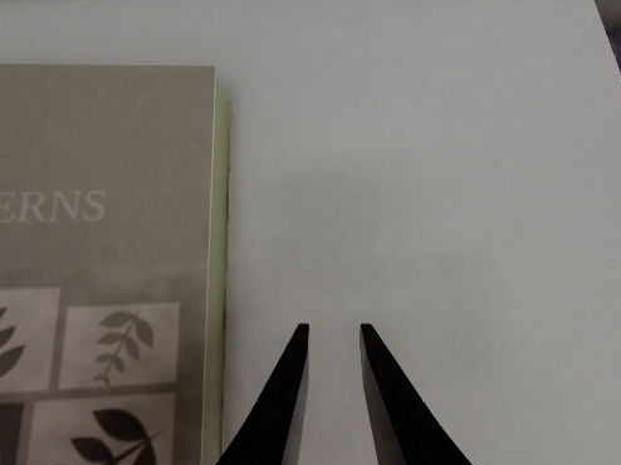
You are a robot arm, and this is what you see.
Along the gripper's pointing direction, how far is the fingertip plane from the spot at (38, 77)?
(a) 135 millimetres
(b) 65 millimetres
-> b
Move the end effector until it points at the spot at (38, 77) — how far in each direction, sideways and vertical?
(a) right 136 millimetres and down 89 millimetres
(b) right 136 millimetres and up 89 millimetres
(c) left 136 millimetres and up 89 millimetres
(d) left 136 millimetres and down 89 millimetres
-> c
